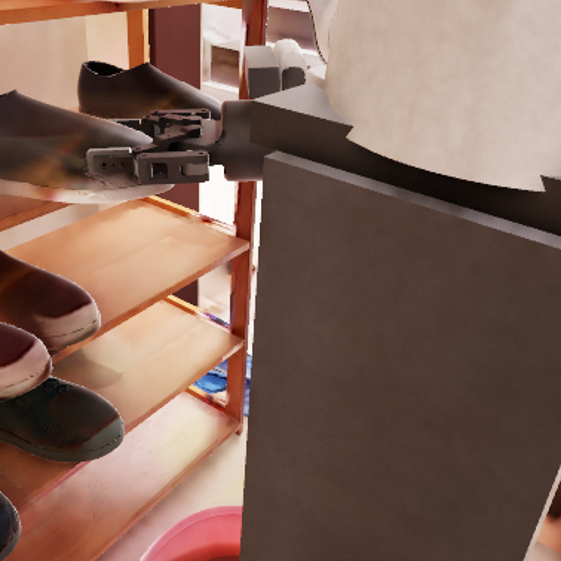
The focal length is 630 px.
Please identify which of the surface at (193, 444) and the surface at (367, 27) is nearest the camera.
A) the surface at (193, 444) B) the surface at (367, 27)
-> B)
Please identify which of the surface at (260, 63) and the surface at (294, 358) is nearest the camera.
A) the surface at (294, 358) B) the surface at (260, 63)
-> A)
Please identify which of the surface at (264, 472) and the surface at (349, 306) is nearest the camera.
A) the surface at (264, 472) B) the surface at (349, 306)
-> B)
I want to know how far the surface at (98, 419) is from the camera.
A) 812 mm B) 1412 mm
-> A)
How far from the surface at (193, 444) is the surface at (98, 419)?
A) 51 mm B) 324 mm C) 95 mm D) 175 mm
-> B)
